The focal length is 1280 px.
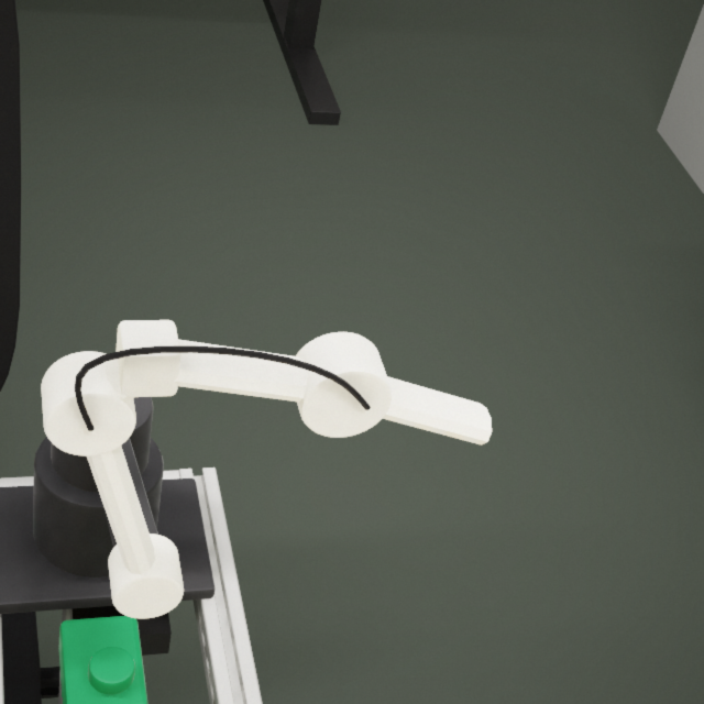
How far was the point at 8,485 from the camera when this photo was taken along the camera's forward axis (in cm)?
96.5

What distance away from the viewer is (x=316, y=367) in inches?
24.33

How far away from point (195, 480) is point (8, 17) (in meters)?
0.396

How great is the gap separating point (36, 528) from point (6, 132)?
1.172 ft

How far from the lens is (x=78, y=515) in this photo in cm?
85.5

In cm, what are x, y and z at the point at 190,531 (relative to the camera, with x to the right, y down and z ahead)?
(-11.9, 13.3, 94.5)

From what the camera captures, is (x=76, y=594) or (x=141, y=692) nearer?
(x=141, y=692)

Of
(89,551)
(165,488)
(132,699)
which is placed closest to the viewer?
(132,699)

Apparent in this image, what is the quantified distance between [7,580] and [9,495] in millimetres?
79

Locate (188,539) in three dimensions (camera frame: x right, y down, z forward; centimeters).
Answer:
(-12.0, 13.7, 93.9)

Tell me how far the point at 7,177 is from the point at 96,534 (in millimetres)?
370

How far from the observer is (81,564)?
34.92 inches

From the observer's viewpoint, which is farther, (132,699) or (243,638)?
(243,638)

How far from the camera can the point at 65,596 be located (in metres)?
0.882

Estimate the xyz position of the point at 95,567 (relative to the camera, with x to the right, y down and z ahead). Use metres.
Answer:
(-0.178, 0.149, 0.889)

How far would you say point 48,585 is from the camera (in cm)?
88.7

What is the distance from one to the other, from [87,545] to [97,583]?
0.123 ft

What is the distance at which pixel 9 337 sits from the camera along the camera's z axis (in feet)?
3.841

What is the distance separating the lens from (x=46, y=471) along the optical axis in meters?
0.866

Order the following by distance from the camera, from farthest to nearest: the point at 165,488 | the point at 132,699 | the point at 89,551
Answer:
the point at 165,488, the point at 89,551, the point at 132,699

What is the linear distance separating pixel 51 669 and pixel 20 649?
0.164 feet

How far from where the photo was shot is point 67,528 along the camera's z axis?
86.6 cm
